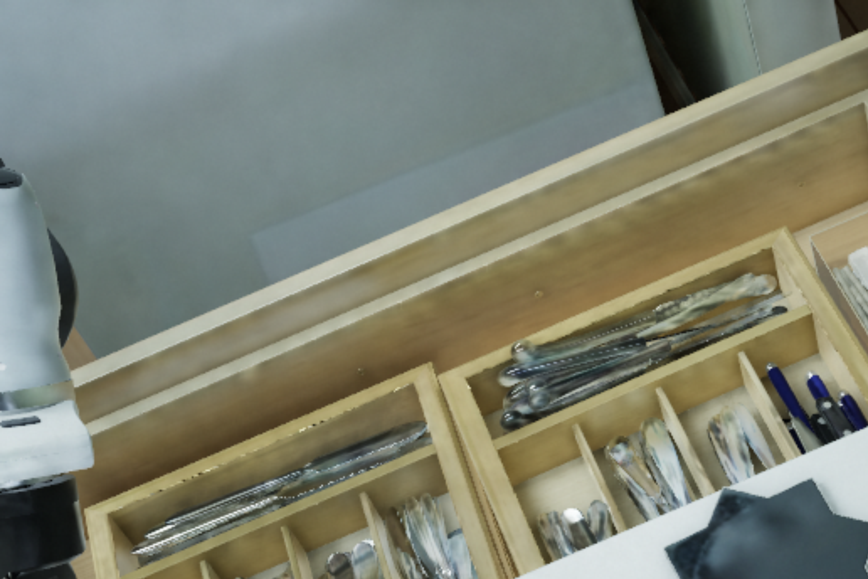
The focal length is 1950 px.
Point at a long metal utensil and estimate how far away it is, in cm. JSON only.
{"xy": [169, 539], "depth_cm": 154.6}
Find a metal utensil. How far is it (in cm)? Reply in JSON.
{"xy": [540, 403], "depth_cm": 148.4}
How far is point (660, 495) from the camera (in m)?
1.436
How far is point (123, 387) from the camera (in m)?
1.520
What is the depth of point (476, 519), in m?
1.447
